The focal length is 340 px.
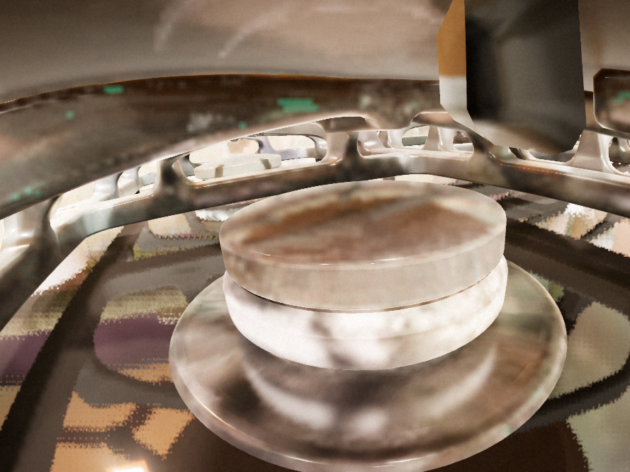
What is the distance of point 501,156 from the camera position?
5.78 inches

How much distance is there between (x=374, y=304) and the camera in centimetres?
5.0

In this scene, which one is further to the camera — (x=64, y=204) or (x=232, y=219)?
(x=64, y=204)

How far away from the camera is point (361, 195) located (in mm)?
72

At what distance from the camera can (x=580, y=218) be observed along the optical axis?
130 millimetres

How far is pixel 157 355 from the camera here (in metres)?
0.071

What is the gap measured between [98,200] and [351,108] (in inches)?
7.06

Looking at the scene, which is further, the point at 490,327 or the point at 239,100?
the point at 490,327

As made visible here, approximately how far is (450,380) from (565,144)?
0.169 ft

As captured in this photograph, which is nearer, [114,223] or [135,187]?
[114,223]

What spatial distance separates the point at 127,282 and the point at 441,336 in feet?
0.370

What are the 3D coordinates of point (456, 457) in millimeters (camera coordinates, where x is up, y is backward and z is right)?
(-32, -39, 21)

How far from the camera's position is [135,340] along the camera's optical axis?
7.7cm

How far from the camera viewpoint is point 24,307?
97 mm

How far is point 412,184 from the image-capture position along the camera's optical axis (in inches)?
3.24

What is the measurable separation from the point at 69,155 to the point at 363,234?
43 mm

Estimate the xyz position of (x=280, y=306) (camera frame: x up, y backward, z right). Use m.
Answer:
(-0.012, -0.057, -0.006)
